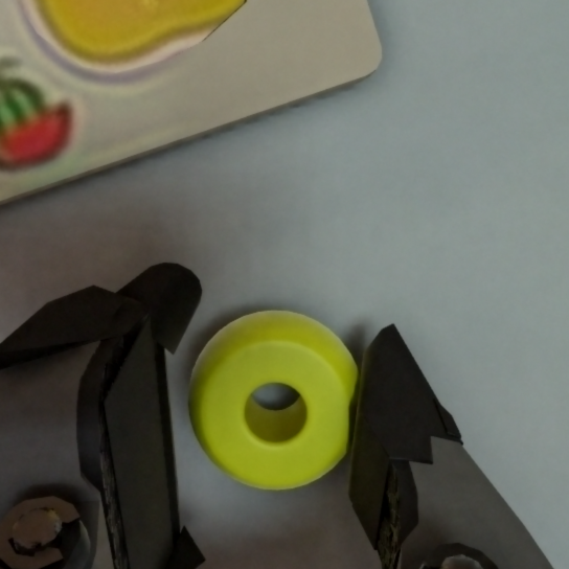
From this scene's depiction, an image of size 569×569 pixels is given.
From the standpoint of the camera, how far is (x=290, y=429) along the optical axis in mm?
125

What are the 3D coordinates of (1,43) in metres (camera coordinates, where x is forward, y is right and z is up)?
(0.128, -0.052, 0.044)

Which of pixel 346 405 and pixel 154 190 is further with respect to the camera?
pixel 154 190

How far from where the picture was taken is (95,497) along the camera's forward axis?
85 millimetres

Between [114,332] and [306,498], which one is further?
[306,498]

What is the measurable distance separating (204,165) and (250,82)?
0.064 ft

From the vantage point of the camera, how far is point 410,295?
14.4 centimetres

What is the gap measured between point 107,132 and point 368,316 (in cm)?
6.2

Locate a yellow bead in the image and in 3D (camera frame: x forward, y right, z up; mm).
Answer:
(272, 464), at (120, -2, -30)

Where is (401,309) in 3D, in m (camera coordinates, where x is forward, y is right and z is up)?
(0.144, 0.023, -0.005)

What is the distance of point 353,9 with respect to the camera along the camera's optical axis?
12.8cm

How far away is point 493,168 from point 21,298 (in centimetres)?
9.7

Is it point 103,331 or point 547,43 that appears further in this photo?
point 547,43

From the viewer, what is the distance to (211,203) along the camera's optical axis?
0.141 metres

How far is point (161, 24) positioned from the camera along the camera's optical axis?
128mm

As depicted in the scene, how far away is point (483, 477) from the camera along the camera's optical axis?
104mm

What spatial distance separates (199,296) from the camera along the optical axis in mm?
105

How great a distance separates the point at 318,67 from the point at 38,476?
0.085 m
